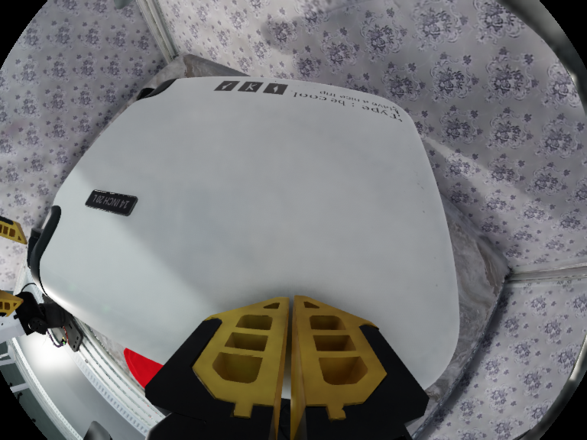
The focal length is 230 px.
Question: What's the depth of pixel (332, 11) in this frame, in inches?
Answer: 9.1

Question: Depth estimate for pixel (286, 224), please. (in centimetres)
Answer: 12.2

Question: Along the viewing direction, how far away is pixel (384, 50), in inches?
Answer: 9.8

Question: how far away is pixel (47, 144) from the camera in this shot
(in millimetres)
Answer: 327

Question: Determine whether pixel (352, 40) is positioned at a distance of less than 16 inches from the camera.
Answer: Yes.

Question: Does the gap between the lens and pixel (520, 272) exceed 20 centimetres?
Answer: Yes.

